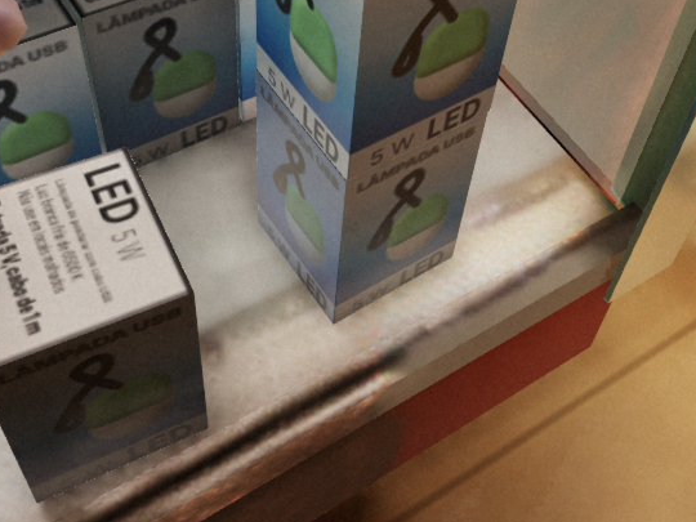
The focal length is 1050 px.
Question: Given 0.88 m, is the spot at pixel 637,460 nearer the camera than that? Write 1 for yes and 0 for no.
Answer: 1

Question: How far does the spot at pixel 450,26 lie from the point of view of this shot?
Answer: 0.303 m

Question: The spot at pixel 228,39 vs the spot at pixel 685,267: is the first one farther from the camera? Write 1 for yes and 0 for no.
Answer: 0

